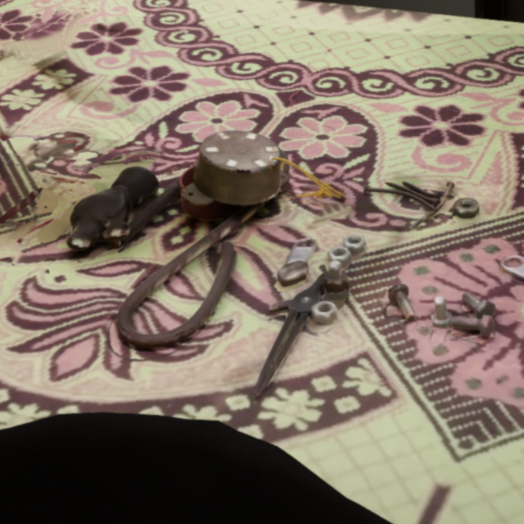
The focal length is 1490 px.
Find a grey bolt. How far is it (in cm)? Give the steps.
Pixel: (460, 322)
Endpoints: (452, 316), (493, 326)
Span in the image = √((493 − 452)² + (326 − 316)²) = 42 px
Physical span ≈ 2.2 cm
Depth = focal length × physical span ÷ span in the image = 1490 × 2.2 ÷ 42 = 78.0 cm
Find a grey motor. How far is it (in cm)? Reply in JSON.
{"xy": [250, 159], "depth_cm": 87.1}
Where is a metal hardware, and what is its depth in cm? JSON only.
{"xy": [289, 275], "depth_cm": 83.1}
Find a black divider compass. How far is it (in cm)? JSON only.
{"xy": [312, 295], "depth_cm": 81.5}
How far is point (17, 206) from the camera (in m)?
0.936
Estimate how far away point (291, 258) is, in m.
0.852
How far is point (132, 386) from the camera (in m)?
0.775
